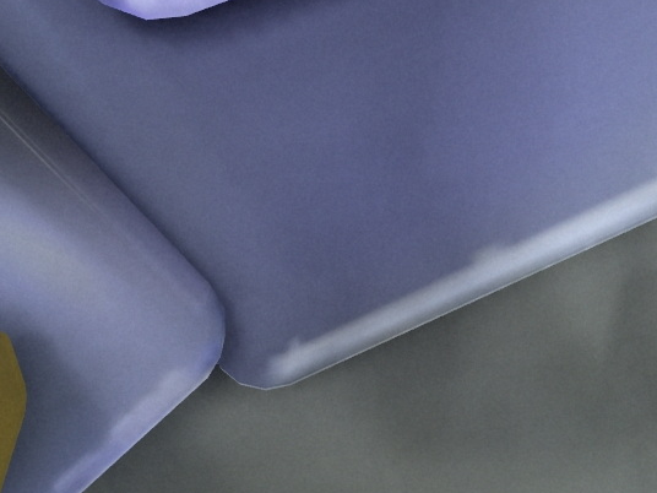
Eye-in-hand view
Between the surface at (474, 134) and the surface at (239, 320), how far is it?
4.8 cm
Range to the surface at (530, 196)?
10.8 cm
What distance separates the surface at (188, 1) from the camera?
8.6 cm
